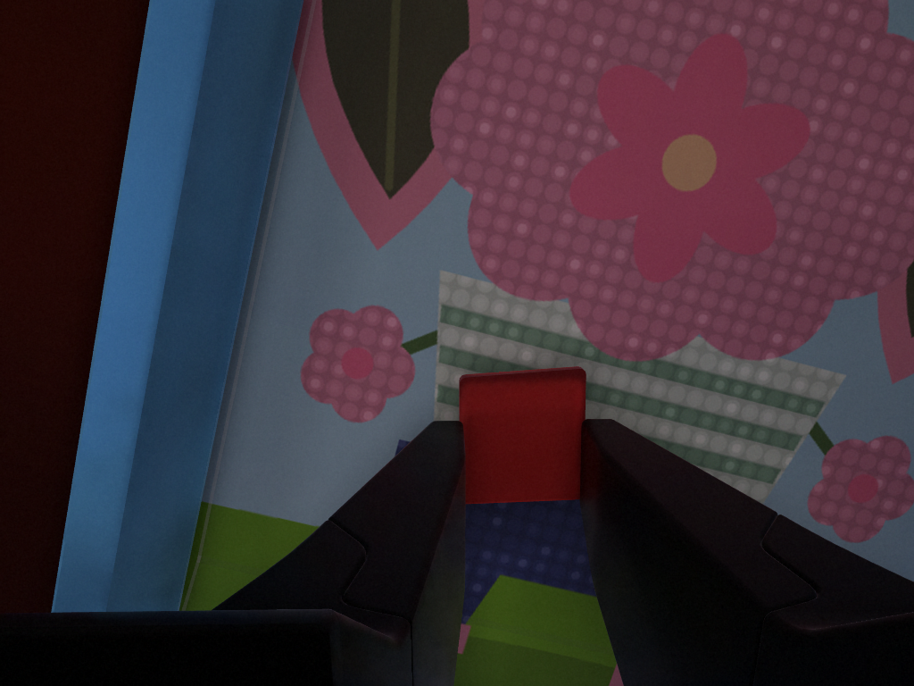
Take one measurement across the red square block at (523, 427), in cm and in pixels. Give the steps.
Physical span ~ 1.8 cm
Endpoints: (521, 370), (526, 501)
Span in the image = sqrt((526 - 521)**2 + (501 - 370)**2) = 131 px
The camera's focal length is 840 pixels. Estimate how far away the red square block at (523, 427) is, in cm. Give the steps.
Depth = focal length * physical span / span in the image = 840 * 1.8 / 131 = 11.5 cm
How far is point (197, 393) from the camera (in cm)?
11.1
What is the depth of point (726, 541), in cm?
7.1
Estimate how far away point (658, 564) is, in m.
0.08
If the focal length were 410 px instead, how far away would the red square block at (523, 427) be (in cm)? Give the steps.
Depth = focal length * physical span / span in the image = 410 * 1.8 / 131 = 5.6 cm
